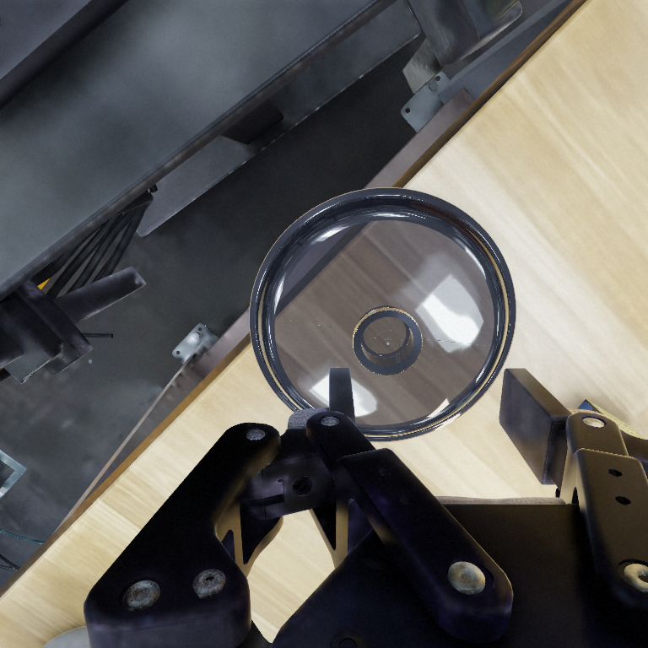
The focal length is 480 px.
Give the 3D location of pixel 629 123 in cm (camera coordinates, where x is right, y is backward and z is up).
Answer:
(12.8, -19.8, 8.4)

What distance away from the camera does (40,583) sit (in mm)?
277

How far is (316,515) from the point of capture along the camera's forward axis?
12.0 cm

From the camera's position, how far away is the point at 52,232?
0.17 metres

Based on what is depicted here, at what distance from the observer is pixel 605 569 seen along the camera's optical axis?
0.230ft

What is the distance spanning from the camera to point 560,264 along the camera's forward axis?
0.22 m

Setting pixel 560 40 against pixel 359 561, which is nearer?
pixel 359 561

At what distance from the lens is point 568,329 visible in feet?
0.74

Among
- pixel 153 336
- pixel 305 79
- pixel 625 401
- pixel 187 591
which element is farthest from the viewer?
pixel 153 336

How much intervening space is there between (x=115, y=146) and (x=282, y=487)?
4.93 inches

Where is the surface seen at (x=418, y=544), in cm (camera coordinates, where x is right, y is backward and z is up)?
(1.5, -7.4, -3.4)

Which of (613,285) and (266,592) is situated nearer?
(613,285)

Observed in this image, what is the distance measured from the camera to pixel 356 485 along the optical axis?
0.297 feet

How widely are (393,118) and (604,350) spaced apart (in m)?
0.76

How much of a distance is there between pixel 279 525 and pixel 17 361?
0.613 feet

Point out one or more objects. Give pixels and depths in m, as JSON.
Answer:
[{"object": "pot lid", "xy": [354, 308], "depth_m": 0.207}]

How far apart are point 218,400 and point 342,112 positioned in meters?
0.77

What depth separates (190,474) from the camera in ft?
0.33
